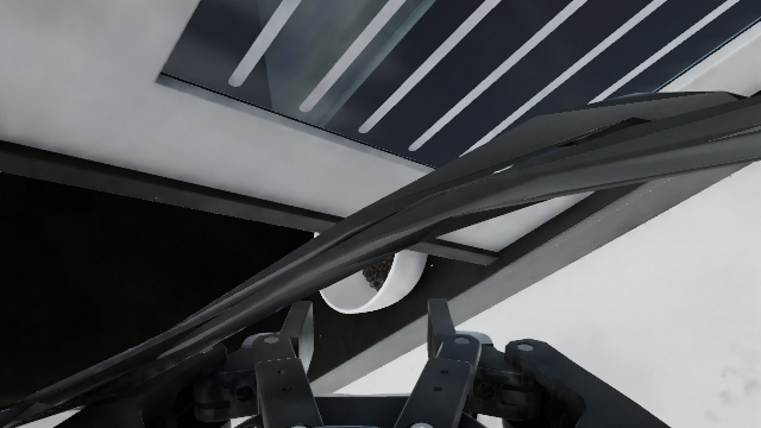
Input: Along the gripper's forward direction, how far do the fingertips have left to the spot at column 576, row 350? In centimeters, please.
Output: 17.8
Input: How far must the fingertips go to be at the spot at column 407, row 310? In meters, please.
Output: 0.231
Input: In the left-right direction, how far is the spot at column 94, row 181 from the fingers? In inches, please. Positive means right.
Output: -4.4
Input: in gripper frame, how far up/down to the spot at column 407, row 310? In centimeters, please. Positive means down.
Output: 7.7
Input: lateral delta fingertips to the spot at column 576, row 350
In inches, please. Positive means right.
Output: 6.1
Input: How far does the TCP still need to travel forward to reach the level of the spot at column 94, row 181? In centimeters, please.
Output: 1.2
